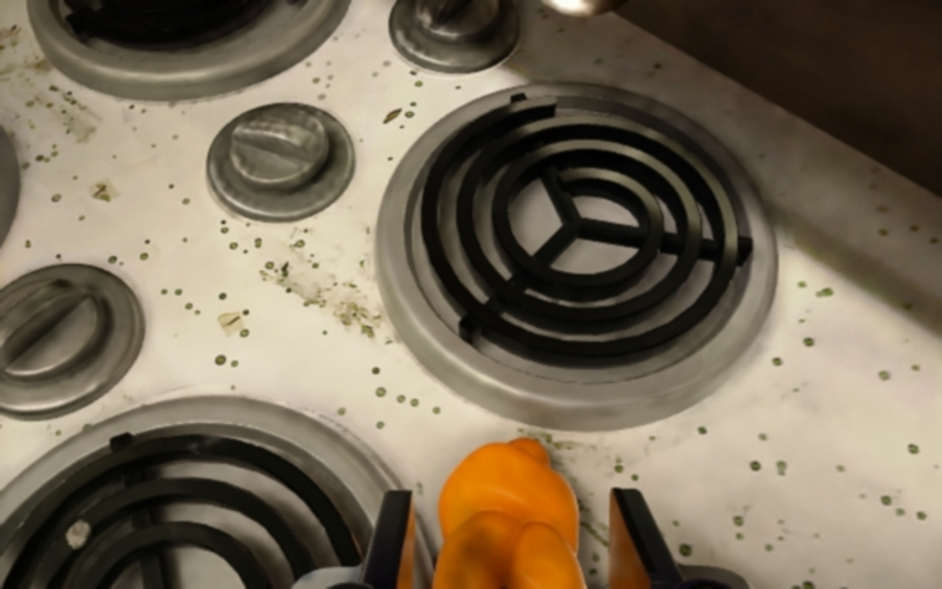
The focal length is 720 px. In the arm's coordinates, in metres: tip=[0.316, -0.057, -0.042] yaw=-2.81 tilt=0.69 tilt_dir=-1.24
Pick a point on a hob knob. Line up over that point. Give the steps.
Hob knob: at (59, 315)
Going straight down, the gripper lands at: (506, 544)
Gap right in the picture ≈ -0.135 m
Gap up in the picture ≈ 0.068 m
Picture right, in the arm's axes = (cos(yaw), sin(yaw)) = (cos(-2.81), sin(-2.81)) = (-0.946, -0.326)
Picture up, in the arm's axes = (-sin(yaw), cos(yaw)) = (0.326, -0.946)
Move = gap right * picture right + gap up * picture up = -0.135 * (-0.946, -0.326) + 0.068 * (0.326, -0.946) = (0.150, -0.020) m
New position = tip + move = (0.316, -0.057) + (0.150, -0.020) = (0.466, -0.077) m
Length of the move = sqrt(0.150^2 + (-0.020)^2) = 0.151 m
Lined up already (within 0.02 m)? 0.151 >= 0.02, so no
